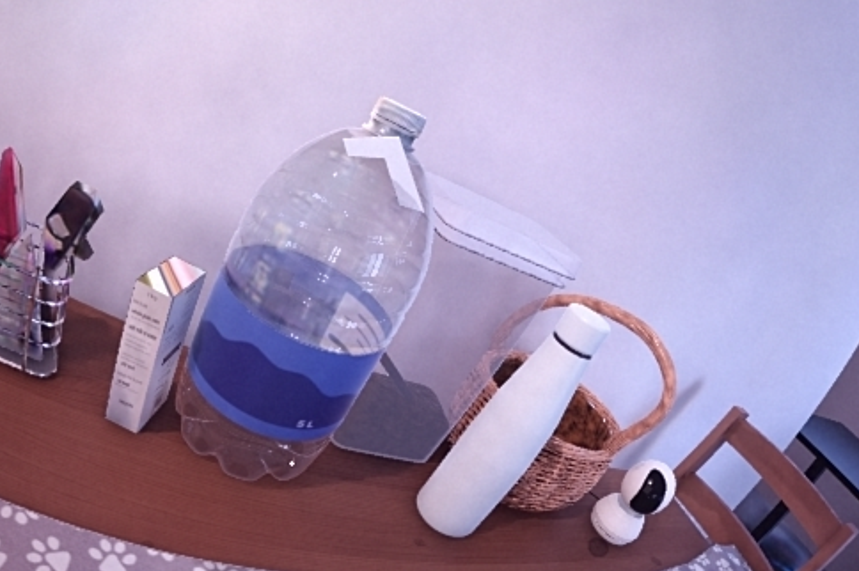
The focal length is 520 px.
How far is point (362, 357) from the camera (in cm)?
37.5
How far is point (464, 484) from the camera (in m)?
0.429
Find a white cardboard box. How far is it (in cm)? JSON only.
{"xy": [171, 320], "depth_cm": 36.6}
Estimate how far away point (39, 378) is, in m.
0.380
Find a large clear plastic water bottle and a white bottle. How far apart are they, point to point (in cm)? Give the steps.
Large clear plastic water bottle: at (307, 220), depth ≈ 33.6 cm
White bottle: at (481, 477), depth ≈ 42.1 cm
Offset across the image ≈ 26.4 cm
Depth offset = 42.1 - 33.6 = 8.5 cm
Distance = √(offset across the image² + depth offset²) = √(26.4² + 8.5²) = 27.7 cm
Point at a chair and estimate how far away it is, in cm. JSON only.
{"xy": [817, 506], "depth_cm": 51.4}
